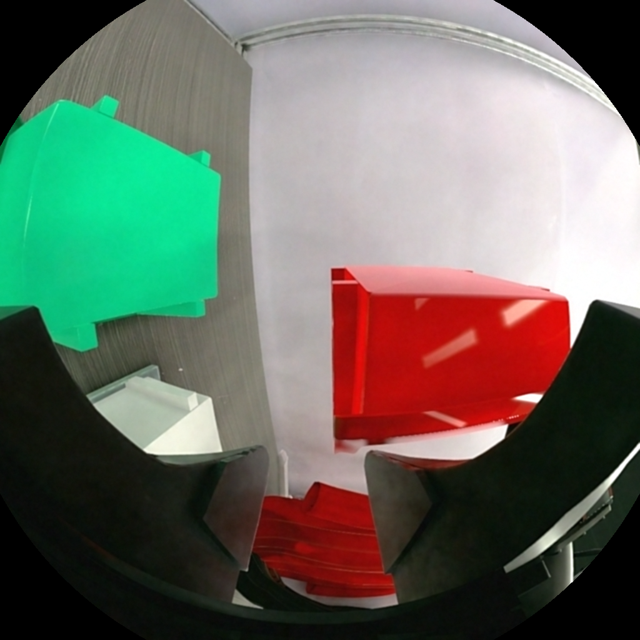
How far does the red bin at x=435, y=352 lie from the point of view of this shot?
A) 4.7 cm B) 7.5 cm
B) 7.5 cm
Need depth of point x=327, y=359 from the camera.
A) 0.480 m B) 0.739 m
A) 0.480 m
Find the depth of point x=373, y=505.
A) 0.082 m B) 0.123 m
A) 0.082 m
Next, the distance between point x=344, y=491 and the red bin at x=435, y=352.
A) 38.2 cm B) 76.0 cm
A) 38.2 cm
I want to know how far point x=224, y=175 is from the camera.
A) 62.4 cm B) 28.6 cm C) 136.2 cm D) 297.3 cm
B) 28.6 cm
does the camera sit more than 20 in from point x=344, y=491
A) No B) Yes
A) No
